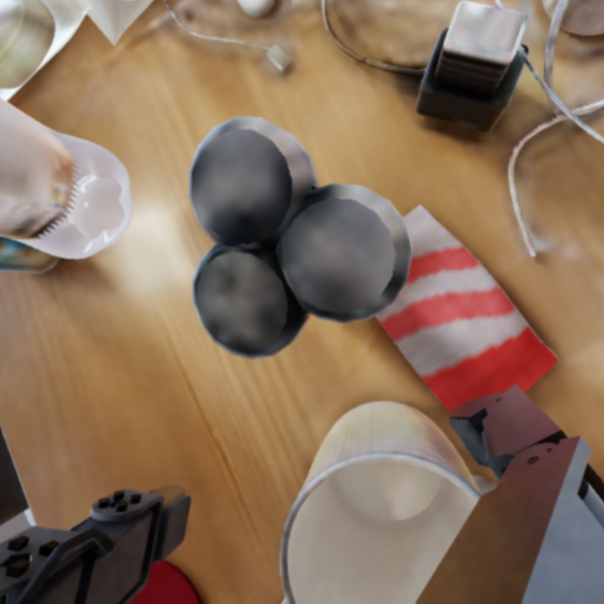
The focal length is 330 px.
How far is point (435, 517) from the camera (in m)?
0.19
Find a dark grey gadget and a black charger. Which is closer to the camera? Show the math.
Dark grey gadget: at (352, 251), depth ≈ 6.5 cm
Black charger: at (481, 68), depth ≈ 15.8 cm
Depths: 6.5 < 15.8
Closer: dark grey gadget
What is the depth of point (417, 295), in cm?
20.3
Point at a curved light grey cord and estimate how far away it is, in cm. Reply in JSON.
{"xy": [556, 18], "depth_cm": 14.6}
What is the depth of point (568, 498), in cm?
6.3
